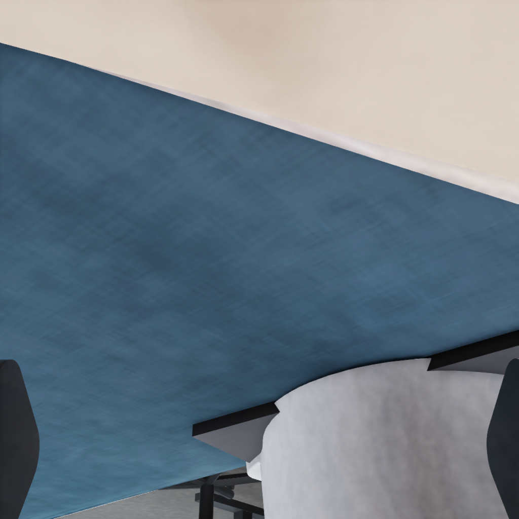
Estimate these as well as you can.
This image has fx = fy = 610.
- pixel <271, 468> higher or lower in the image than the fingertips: lower
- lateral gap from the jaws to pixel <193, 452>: left by 0.036 m
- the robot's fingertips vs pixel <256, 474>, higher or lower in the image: higher
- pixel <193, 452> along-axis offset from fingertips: 0.154 m
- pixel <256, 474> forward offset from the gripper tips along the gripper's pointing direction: 0.147 m
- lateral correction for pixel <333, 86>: right
